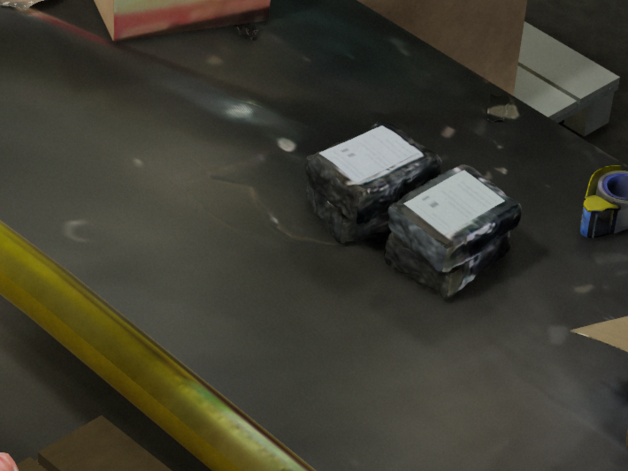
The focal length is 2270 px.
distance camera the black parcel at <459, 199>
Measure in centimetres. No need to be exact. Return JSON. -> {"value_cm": 364}
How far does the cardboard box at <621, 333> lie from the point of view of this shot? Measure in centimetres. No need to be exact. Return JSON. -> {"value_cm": 337}
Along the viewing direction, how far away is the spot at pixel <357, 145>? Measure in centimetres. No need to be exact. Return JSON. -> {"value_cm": 372}
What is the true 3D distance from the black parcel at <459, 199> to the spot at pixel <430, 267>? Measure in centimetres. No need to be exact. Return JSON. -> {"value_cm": 12}
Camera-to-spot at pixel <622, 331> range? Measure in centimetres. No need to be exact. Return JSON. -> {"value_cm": 338}
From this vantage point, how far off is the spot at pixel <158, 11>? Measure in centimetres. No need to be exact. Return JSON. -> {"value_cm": 413}
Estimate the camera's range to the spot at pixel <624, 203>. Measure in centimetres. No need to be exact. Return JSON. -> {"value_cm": 377}
